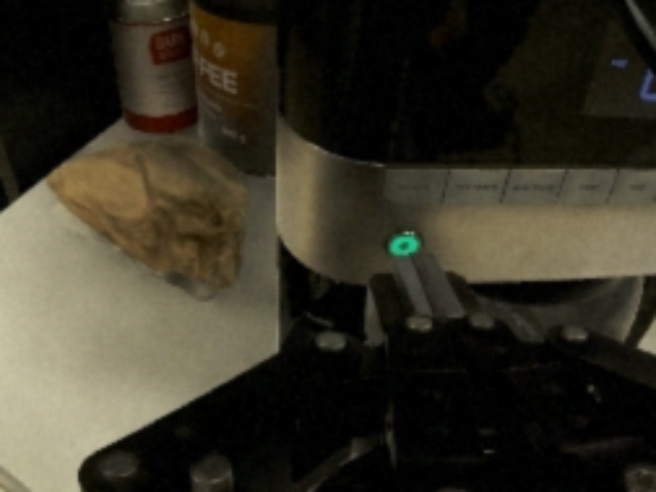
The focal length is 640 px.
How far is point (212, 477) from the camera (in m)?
0.08
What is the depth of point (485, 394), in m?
0.10
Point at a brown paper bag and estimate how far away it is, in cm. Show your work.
Position in the image: (191, 193)
Endpoints: (127, 255), (190, 141)
Span in the image = √((190 − 127)² + (255 − 141)²) = 130 px
Real span ≈ 10.2 cm
Depth = focal length × real span ÷ span in the image = 640 × 10.2 ÷ 130 = 50.2 cm
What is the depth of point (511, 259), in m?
0.18
